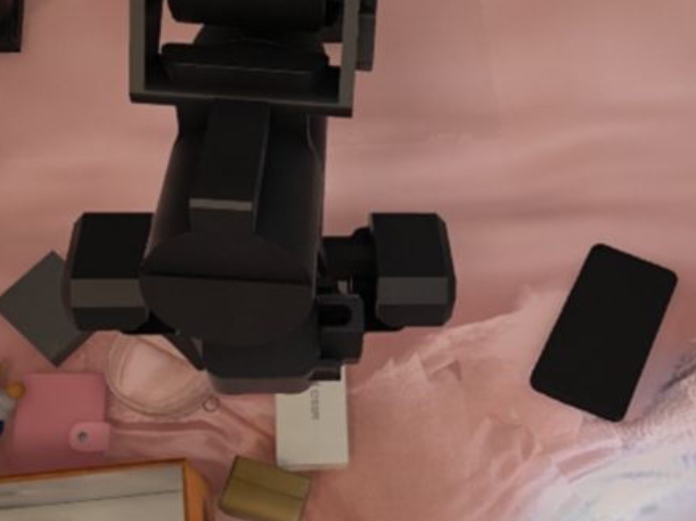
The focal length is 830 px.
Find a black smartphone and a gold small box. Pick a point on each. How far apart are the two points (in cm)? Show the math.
Black smartphone: pixel (580, 364), depth ≈ 61.1 cm
Gold small box: pixel (260, 502), depth ≈ 59.0 cm
Offset in the image plane ≈ 25.4 cm
Depth offset = 61.1 − 59.0 = 2.1 cm
Straight-line distance = √(offset in the image plane² + depth offset²) = √(25.4² + 2.1²) = 25.5 cm
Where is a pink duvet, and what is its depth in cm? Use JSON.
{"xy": [566, 27], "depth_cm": 77.2}
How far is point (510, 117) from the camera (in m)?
0.766
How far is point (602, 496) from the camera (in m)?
0.550
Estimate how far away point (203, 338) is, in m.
0.290
